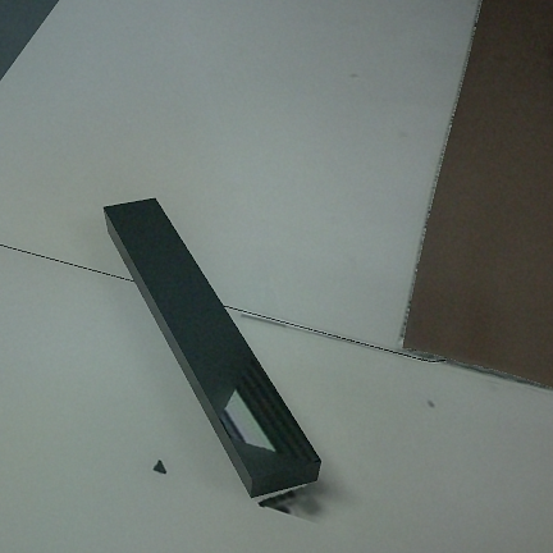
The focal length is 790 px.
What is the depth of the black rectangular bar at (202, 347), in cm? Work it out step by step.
Physical span ≈ 5.7 cm
Opposite edges: (178, 361), (237, 328)
Span in pixels = √((237 − 178)² + (361 − 328)²) = 68 px
Depth = focal length × physical span ÷ span in pixels = 790 × 5.7 ÷ 68 = 66.2 cm
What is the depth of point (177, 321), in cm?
64.2
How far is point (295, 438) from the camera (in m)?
0.575
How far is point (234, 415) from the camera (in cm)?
58.9
